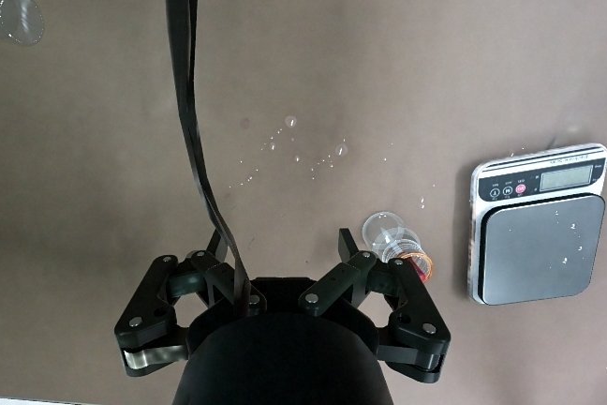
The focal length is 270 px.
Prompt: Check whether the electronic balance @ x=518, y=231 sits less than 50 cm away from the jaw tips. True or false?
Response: true

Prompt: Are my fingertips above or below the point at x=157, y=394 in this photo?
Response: above

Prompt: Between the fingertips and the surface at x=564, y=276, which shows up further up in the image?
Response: the fingertips

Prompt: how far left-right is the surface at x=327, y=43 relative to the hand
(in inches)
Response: 2.0 in to the right

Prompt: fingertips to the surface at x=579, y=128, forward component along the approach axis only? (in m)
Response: approximately 0.134 m

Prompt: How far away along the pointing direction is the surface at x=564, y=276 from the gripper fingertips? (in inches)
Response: approximately 3.7 in

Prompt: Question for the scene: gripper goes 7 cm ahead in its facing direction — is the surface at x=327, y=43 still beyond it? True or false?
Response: true

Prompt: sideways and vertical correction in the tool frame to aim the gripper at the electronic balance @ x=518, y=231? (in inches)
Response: 11.3 in to the right, 2.0 in down

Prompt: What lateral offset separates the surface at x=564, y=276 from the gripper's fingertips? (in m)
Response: 0.362 m to the right

